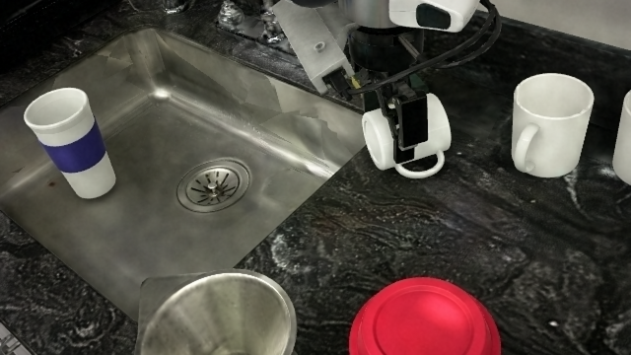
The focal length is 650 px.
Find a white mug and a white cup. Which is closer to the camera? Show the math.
White mug: pixel (560, 132), depth: about 67.0 cm
White cup: pixel (81, 160), depth: about 95.5 cm
Depths: 67.0 < 95.5
Closer to the camera: white mug
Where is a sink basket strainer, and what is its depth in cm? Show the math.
Pixel: (216, 182)
Opposite edges: (187, 186), (237, 186)
Span in pixels = 237 - 187 = 50 px
Physical span: about 8.2 cm
Depth = focal length * physical span / span in pixels = 650 * 8.2 / 50 = 106.6 cm
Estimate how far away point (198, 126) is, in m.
1.113
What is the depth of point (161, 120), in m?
1.142
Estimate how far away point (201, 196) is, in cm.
101.9
